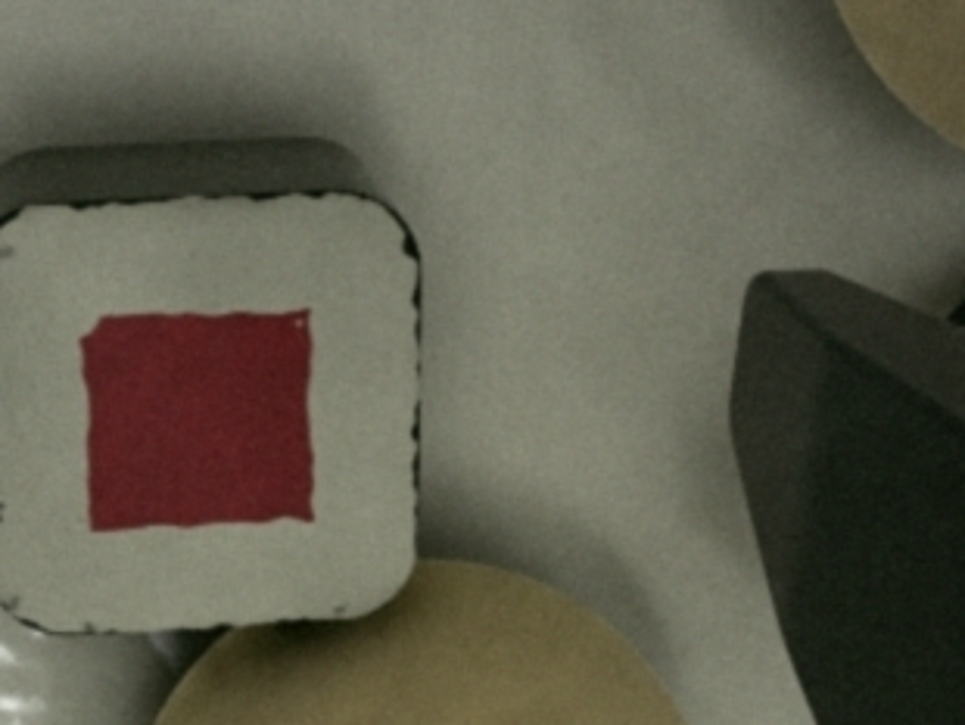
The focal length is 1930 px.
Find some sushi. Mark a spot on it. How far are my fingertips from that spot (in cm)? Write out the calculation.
Where the fingertips would meet: pixel (332, 370), depth ~ 11.1 cm
Sushi: pixel (216, 474), depth ~ 17.9 cm
Ahead = object depth - fingertip depth = 17.9 - 11.1 = 6.8 cm
Right of the fingertips ~ -0.7 cm
Down from the fingertips ~ 0.6 cm
Total distance = sqrt(ahead**2 + right**2 + down**2) = sqrt(6.8**2 + (-0.7)**2 + 0.6**2) = 6.9 cm
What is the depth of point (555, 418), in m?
0.206
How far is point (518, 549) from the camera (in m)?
0.211
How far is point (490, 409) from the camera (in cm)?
20.6
